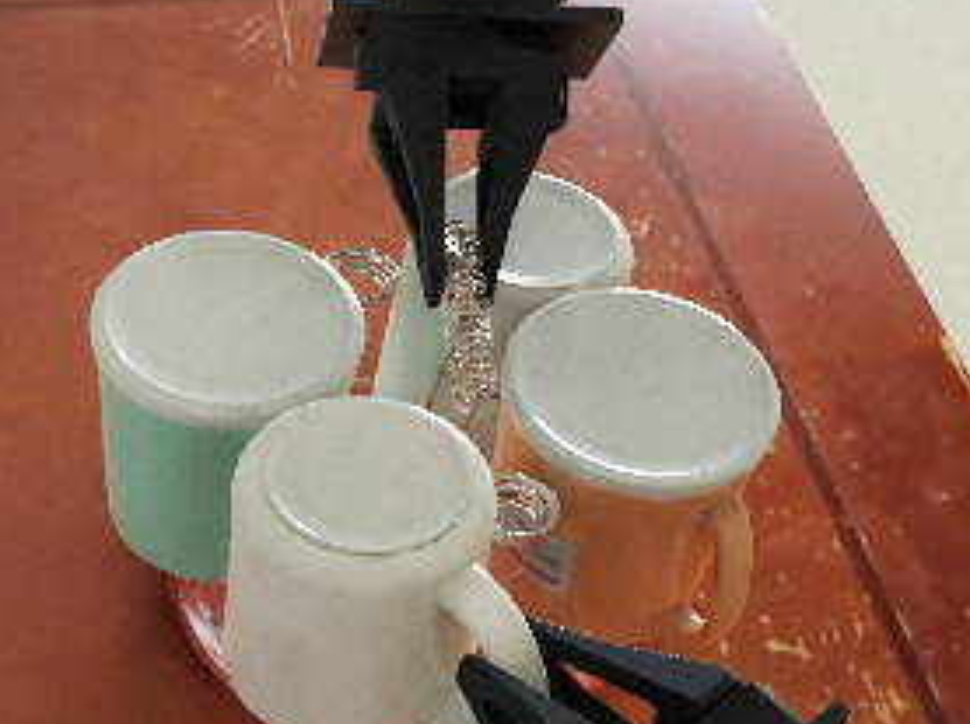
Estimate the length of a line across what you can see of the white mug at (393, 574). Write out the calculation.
True span ≈ 9.0 cm
Opposite edges: (227, 569), (493, 577)
Span in the image = √((493 − 227)² + (577 − 569)²) = 266 px
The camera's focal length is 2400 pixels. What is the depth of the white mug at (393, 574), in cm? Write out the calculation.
Depth = focal length × true span / span in the image = 2400 × 9.0 / 266 = 81.2 cm
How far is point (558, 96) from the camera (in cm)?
83.2
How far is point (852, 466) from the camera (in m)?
1.020
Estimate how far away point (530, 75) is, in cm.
83.1
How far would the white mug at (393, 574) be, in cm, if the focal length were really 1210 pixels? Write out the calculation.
Depth = focal length × true span / span in the image = 1210 × 9.0 / 266 = 40.9 cm
